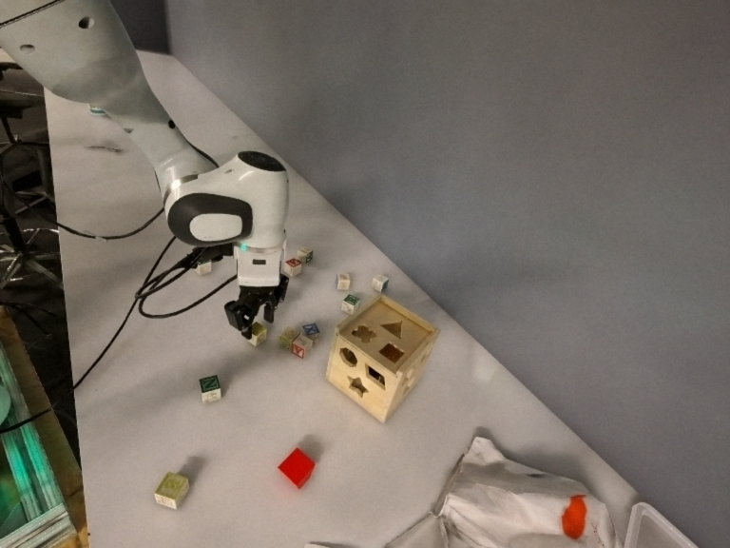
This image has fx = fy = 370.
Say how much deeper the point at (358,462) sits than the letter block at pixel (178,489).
10.5cm.
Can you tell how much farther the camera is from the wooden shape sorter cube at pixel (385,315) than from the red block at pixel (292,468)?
15.7cm.
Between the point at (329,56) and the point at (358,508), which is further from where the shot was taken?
The point at (329,56).
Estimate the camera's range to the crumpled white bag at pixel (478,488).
56.7cm.
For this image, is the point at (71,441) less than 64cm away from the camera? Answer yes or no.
No.
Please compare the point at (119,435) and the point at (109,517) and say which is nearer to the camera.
The point at (109,517).
